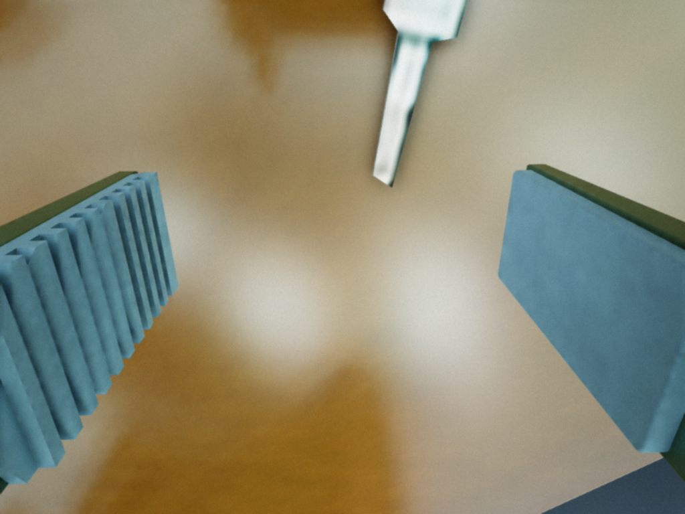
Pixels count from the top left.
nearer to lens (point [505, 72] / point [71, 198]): point [71, 198]
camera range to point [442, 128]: 16 centimeters
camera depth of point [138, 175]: 8 centimeters
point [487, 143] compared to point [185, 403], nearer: point [487, 143]
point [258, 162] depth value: 16 centimeters
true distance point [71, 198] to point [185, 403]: 21 centimeters
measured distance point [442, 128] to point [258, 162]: 7 centimeters
